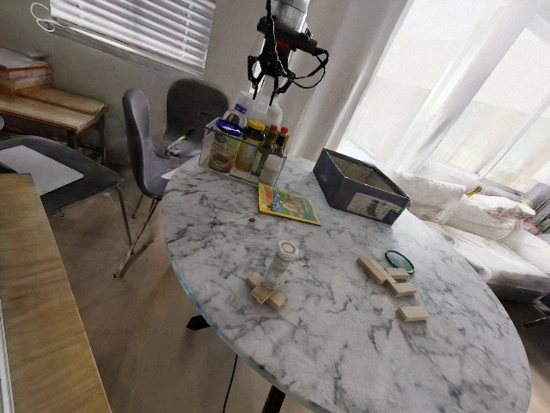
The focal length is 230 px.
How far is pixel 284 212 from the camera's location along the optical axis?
2.197 ft

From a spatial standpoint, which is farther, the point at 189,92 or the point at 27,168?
the point at 189,92

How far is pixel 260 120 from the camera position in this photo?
0.79 meters

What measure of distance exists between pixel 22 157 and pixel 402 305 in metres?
1.36

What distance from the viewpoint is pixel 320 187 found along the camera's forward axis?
93.6 cm

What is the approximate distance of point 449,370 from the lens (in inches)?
16.96

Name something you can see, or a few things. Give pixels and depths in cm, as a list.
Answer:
- chair (159,170): 118.6 cm
- small white bottle (274,268): 37.6 cm
- wooden block (406,291): 55.4 cm
- wooden bench (31,107): 123.5 cm

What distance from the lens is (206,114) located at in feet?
5.60

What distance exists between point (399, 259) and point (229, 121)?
66.3 centimetres

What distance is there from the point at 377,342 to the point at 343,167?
784 millimetres

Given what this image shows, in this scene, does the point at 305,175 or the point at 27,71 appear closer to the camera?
the point at 305,175

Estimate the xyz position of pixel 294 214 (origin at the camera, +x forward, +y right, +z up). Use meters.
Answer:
(0.677, 0.056, -0.024)

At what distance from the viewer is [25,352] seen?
0.27 meters

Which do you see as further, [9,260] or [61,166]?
[61,166]

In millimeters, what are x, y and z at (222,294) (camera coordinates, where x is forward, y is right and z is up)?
(393, -89, -148)

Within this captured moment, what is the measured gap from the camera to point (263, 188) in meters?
0.72

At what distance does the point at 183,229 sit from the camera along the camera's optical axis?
486mm

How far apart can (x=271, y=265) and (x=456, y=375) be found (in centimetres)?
39.9
